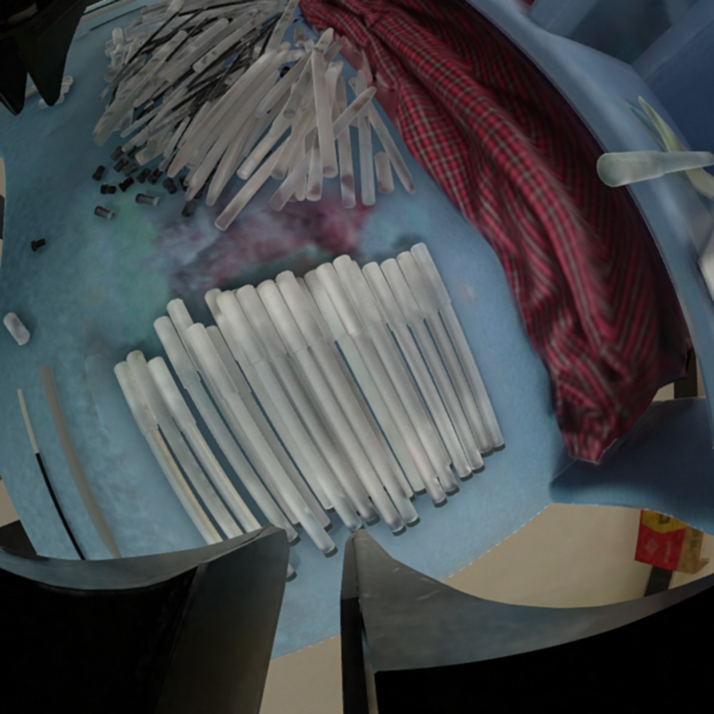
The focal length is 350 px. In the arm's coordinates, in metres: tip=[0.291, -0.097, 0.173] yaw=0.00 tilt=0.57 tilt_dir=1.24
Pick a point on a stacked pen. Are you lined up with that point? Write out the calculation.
Stacked pen: pixel (271, 386)
Going straight down, the gripper lands at: (298, 468)
Offset right in the image: about -0.014 m
Offset up in the image: about 0.044 m
Image right, in the arm's axes = (cos(yaw), sin(yaw)) = (cos(0.00), sin(0.00)) = (1.000, 0.000)
Image up, in the arm's axes = (-sin(yaw), cos(yaw)) = (0.000, 1.000)
Move = offset right * image right + offset up * image up = -0.014 * (1.000, 0.000) + 0.044 * (0.000, 1.000) = (-0.014, 0.044) m
New position = tip + move = (0.291, -0.097) + (-0.014, 0.044) = (0.277, -0.053) m
Distance to move = sqrt((-0.014)^2 + 0.044^2) = 0.046 m
Lined up (within 0.02 m)? 0.046 >= 0.02, so no
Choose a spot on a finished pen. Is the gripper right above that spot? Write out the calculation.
Finished pen: pixel (128, 382)
Going straight down, the gripper lands at: (298, 468)
Offset right in the image: about -0.096 m
Offset up in the image: about 0.044 m
Image right, in the arm's axes = (cos(yaw), sin(yaw)) = (cos(0.00), sin(0.00)) = (1.000, 0.000)
Image up, in the arm's axes = (-sin(yaw), cos(yaw)) = (0.000, 1.000)
Move = offset right * image right + offset up * image up = -0.096 * (1.000, 0.000) + 0.044 * (0.000, 1.000) = (-0.096, 0.044) m
New position = tip + move = (0.291, -0.097) + (-0.096, 0.044) = (0.195, -0.053) m
Distance to move = sqrt((-0.096)^2 + 0.044^2) = 0.106 m
Lined up (within 0.02 m)? 0.106 >= 0.02, so no
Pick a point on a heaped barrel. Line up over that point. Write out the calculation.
Heaped barrel: pixel (260, 80)
Going straight down, the gripper lands at: (298, 468)
Offset right in the image: about -0.042 m
Offset up in the image: about 0.250 m
Image right, in the arm's axes = (cos(yaw), sin(yaw)) = (cos(0.00), sin(0.00)) = (1.000, 0.000)
Image up, in the arm's axes = (-sin(yaw), cos(yaw)) = (0.000, 1.000)
Move = offset right * image right + offset up * image up = -0.042 * (1.000, 0.000) + 0.250 * (0.000, 1.000) = (-0.042, 0.250) m
New position = tip + move = (0.291, -0.097) + (-0.042, 0.250) = (0.249, 0.153) m
Distance to move = sqrt((-0.042)^2 + 0.250^2) = 0.254 m
Already lined up (within 0.02 m)? 0.254 >= 0.02, so no
